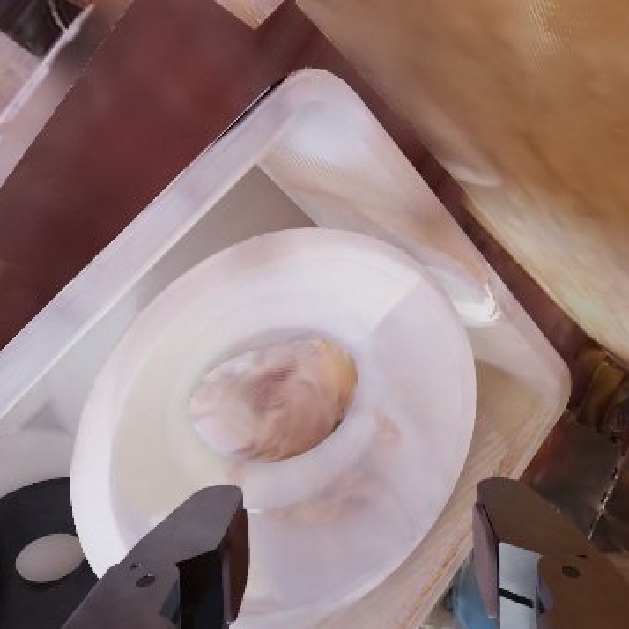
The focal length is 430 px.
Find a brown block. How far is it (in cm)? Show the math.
Position in the image: (622, 392)
Edge pixels: (597, 429), (623, 368)
Apparent size = sqrt((623 - 597)^2 + (429 - 368)^2) = 66 px
Physical size: about 14.8 cm
Depth = focal length * physical size / apparent size = 430 * 14.8 / 66 = 96.4 cm
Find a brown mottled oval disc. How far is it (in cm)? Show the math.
Position in the image: (318, 395)
Edge pixels: (194, 422), (357, 382)
Apparent size = sqrt((357 - 194)^2 + (422 - 382)^2) = 168 px
Physical size: about 17.6 cm
Depth = focal length * physical size / apparent size = 430 * 17.6 / 168 = 45.0 cm
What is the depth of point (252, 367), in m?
0.433
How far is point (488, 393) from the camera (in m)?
0.518
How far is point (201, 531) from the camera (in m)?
0.148
